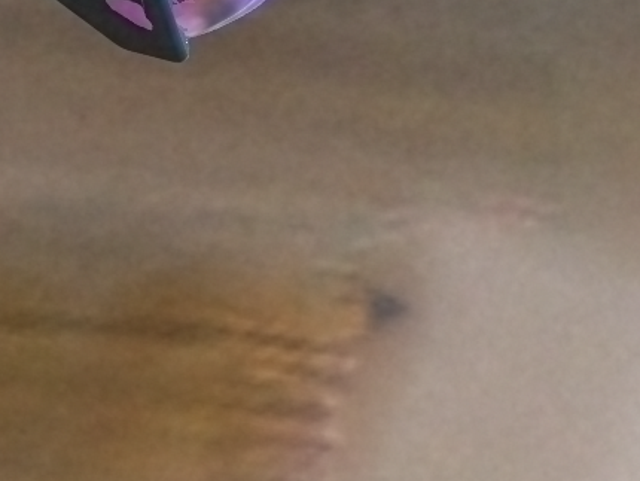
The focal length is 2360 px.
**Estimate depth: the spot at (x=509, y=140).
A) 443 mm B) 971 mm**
A)

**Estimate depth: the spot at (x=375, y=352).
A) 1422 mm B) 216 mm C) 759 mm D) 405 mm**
D)

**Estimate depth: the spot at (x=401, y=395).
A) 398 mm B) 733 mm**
A)

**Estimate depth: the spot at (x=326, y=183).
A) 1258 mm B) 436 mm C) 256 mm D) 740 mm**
B)

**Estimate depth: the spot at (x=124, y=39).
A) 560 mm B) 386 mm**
B)

